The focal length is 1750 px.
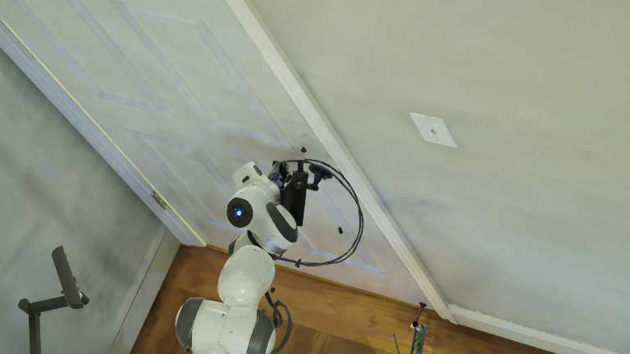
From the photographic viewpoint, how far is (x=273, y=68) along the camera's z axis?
12.628 feet

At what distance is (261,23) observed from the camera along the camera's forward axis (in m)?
3.64

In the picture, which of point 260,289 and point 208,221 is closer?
point 260,289

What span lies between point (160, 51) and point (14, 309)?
1066 mm

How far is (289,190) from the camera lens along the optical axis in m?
4.17

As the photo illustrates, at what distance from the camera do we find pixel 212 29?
3.80m

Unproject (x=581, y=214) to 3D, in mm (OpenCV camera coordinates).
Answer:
(597, 84, 3917)

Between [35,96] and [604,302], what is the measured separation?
1582mm

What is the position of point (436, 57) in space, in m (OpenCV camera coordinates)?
(0.242, -0.237, 3.467)

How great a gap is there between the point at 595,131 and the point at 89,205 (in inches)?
76.17

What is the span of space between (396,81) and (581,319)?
1220 millimetres

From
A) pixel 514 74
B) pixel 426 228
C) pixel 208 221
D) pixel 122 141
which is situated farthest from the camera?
pixel 208 221

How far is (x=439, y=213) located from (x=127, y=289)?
4.375ft

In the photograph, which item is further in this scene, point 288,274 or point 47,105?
point 288,274

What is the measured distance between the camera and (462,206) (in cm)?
418.5

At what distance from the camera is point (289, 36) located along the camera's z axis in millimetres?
3668

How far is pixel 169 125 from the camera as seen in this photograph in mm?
4526

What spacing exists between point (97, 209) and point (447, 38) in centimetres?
191.5

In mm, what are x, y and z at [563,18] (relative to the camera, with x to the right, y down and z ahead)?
(440, -281, 3099)

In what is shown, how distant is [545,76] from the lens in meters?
3.35

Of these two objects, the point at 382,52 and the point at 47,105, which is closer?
the point at 382,52

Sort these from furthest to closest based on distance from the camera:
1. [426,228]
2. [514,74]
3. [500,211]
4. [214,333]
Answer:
1. [426,228]
2. [500,211]
3. [214,333]
4. [514,74]

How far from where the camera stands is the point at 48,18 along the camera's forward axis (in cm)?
415.5
